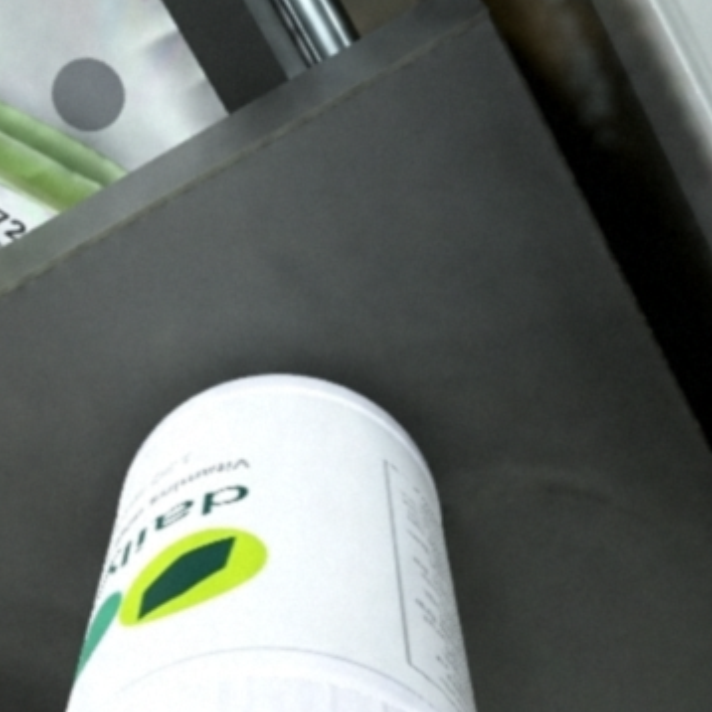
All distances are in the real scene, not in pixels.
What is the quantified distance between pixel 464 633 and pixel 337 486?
0.217ft

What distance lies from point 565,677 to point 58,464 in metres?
0.092

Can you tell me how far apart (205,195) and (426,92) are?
0.035 m

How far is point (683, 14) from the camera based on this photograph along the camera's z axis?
0.485ft

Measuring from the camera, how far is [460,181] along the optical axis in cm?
22.1

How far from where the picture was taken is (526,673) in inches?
9.89

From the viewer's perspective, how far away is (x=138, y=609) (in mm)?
169

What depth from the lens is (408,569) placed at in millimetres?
182

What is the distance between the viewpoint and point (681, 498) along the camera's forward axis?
24.1cm

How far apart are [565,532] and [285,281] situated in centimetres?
6.2

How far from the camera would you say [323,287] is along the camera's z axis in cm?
22.6

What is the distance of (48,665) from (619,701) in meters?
0.097

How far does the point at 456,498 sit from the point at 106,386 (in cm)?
5.9

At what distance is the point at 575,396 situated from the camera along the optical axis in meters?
0.234

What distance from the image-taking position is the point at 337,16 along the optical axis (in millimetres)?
319

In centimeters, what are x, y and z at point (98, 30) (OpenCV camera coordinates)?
(-5.7, -7.2, 33.0)

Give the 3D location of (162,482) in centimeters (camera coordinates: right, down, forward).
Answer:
(-2.7, 1.7, 20.2)

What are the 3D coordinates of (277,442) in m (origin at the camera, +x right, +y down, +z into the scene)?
(-0.011, 0.012, 0.202)
